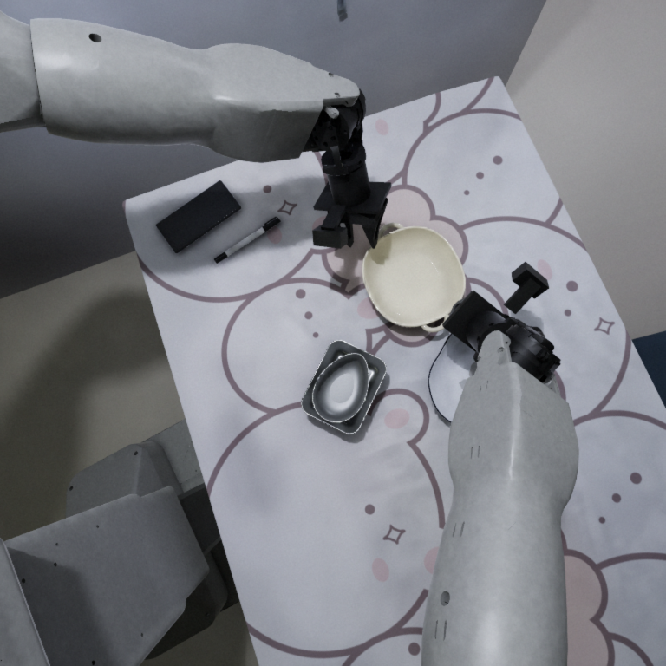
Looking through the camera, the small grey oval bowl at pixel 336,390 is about 73.6 cm away.
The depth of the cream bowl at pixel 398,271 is 79.2 cm.
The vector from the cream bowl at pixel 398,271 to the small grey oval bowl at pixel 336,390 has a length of 24.1 cm.
